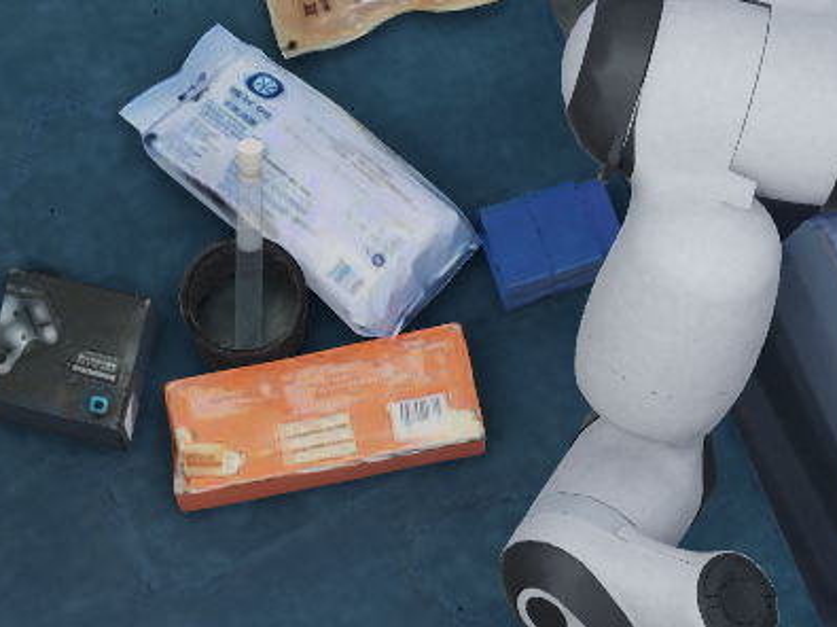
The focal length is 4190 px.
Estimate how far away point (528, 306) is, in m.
3.10
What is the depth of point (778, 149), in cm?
247.2
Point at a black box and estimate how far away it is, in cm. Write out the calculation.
Location: (98, 369)
Opposite edges: (52, 434), (87, 283)
Span in the image = √((87 - 52)² + (434 - 283)²) = 155 px
Physical span ≈ 11.6 cm
Depth = focal length · physical span / span in the image = 4190 · 11.6 / 155 = 313.6 cm
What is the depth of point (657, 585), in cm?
272.5
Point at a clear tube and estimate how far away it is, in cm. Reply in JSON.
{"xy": [251, 221], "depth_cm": 299.6}
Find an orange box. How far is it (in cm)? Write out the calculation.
Location: (276, 422)
Opposite edges: (173, 447), (474, 387)
Span in the image = √((474 - 173)² + (447 - 387)²) = 307 px
Physical span ≈ 22.2 cm
Depth = focal length · physical span / span in the image = 4190 · 22.2 / 307 = 303.0 cm
